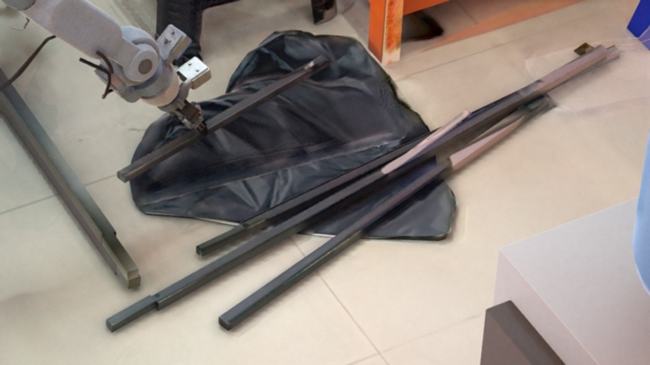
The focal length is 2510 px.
- Are the camera and the black metal bar seen at (x=138, y=168) less than 2 m apart?
- no
- Give me the depth of the surface at (x=418, y=187). Reply in plain English.
- The distance from the camera to the surface at (x=418, y=187) is 4.44 m.
- Which one is closer to the lens, the surface at (x=321, y=295) or the surface at (x=540, y=288), in this image? Reply in plain English.
- Checking the surface at (x=321, y=295) against the surface at (x=540, y=288), the one with less depth is the surface at (x=540, y=288).
- closer to camera: the surface at (x=533, y=364) or the surface at (x=50, y=68)? Reply in plain English.
- The nearer to the camera, of the surface at (x=533, y=364) and the surface at (x=50, y=68), is the surface at (x=533, y=364).
- The surface at (x=603, y=349) from the black metal bar seen at (x=138, y=168), distance? Reply in plain English.
- The direct distance between the surface at (x=603, y=349) and the black metal bar seen at (x=138, y=168) works out to 1.68 m.
- please estimate depth for the surface at (x=603, y=349)
Reply in plain English.
- The surface at (x=603, y=349) sits 2.72 m from the camera.
- Camera distance of the surface at (x=154, y=225)? Reply in plain English.
- The depth at the surface at (x=154, y=225) is 4.37 m.
